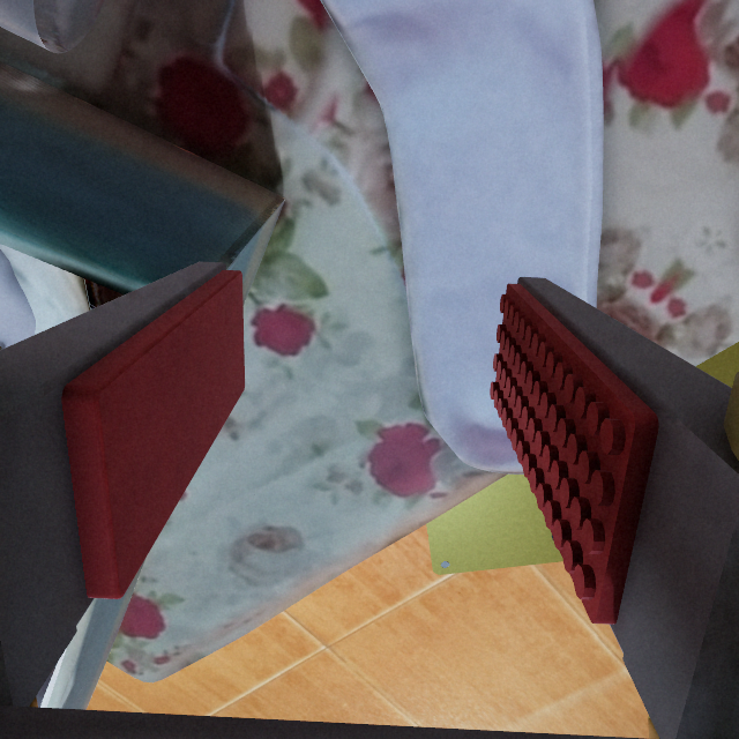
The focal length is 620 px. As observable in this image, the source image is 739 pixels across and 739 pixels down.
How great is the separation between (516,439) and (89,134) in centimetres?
17.3

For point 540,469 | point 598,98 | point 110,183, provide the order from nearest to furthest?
point 540,469, point 110,183, point 598,98

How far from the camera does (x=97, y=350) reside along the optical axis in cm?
5.8

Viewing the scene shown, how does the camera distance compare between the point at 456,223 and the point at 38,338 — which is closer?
the point at 38,338

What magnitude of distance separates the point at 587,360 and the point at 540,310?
0.073ft

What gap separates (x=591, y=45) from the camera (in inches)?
8.31

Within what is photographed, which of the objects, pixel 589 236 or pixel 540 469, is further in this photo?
pixel 589 236

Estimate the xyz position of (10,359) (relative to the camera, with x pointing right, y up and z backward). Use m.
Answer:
(-0.031, 0.001, -0.054)

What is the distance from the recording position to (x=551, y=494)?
0.237 ft

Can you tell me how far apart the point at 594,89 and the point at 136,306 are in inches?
7.86

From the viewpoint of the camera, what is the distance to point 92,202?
150mm

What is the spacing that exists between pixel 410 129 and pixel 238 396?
154 mm

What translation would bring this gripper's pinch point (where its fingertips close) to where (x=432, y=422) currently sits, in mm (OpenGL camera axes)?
(28, -29, -167)

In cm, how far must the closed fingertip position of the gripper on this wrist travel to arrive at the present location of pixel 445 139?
14.4

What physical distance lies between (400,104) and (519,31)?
46 mm

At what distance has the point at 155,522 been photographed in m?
0.066

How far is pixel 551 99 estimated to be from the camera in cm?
21.8

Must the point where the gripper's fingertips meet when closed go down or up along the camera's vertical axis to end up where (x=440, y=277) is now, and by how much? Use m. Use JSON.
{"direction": "up", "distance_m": 0.031}

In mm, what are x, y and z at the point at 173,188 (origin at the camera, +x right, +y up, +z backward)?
(-59, 54, -185)

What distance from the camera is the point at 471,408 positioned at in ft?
0.879

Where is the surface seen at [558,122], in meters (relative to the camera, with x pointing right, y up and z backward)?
(0.067, 0.088, -0.221)

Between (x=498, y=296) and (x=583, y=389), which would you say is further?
(x=498, y=296)

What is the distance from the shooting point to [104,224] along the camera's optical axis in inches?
5.59

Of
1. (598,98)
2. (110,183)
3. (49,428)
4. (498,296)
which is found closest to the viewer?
(49,428)

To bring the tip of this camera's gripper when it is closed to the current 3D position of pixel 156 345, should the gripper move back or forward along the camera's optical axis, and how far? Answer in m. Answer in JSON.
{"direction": "back", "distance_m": 0.042}

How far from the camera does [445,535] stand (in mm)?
873

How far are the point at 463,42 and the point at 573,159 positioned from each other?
5.7 cm
